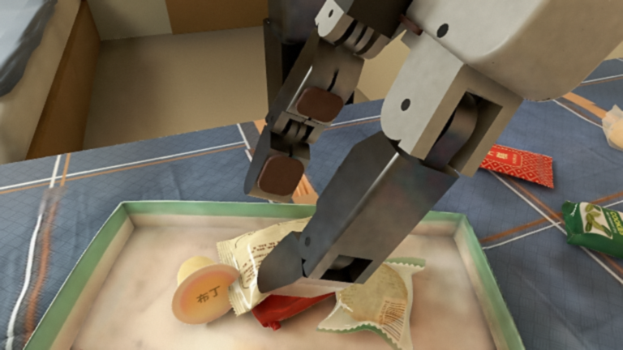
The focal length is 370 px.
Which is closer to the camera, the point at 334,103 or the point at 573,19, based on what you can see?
the point at 573,19

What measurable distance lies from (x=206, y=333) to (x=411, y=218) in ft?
0.57

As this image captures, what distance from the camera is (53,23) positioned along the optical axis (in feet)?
5.50

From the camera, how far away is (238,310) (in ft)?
0.80

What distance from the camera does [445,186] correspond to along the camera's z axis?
0.15 meters

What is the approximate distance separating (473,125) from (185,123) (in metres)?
1.86

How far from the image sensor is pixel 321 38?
226 millimetres

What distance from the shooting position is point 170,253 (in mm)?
306

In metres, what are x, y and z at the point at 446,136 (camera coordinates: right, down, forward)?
(0.051, -0.015, 0.138)

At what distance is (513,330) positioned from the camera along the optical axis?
23.5cm

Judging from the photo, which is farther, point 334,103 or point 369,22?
point 334,103

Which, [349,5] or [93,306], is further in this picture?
[93,306]

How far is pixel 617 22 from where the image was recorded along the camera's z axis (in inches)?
4.34

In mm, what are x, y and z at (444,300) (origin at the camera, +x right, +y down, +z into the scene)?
(101, 95, 277)

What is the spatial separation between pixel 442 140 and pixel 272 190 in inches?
6.11

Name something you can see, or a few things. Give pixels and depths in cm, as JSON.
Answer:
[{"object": "pale yellow pudding cup", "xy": [200, 306], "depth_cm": 25.2}, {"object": "red patterned snack pack", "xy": [522, 164], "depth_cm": 39.8}]

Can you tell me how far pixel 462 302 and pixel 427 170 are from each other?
17.8 centimetres

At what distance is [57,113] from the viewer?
143.9 cm
